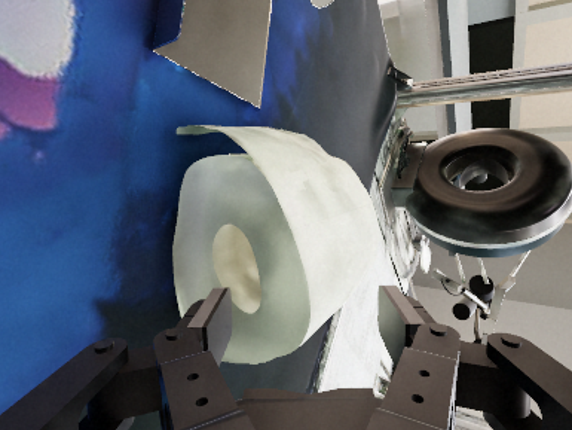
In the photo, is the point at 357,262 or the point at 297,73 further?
the point at 297,73

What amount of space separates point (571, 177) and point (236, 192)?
1.704 ft

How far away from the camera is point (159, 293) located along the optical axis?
0.659 ft

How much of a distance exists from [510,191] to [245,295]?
451 millimetres

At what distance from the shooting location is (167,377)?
0.261 ft

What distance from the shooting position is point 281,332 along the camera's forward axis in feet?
0.554

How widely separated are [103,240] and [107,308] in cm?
3.5

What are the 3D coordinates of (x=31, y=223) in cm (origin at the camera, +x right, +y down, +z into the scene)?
(-10.5, 0.3, 14.6)

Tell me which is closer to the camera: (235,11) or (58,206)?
(58,206)

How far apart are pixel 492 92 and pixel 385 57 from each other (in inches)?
6.69

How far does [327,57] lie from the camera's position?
0.362m

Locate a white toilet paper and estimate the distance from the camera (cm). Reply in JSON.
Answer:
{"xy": [239, 213], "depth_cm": 17.3}

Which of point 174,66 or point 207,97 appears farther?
point 207,97

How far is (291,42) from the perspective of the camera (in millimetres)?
302

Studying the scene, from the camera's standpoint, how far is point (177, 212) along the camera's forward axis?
20.8 centimetres

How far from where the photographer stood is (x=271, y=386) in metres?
0.305

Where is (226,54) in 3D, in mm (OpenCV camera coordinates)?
(-40, -108, 227)

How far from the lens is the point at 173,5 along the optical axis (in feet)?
0.577
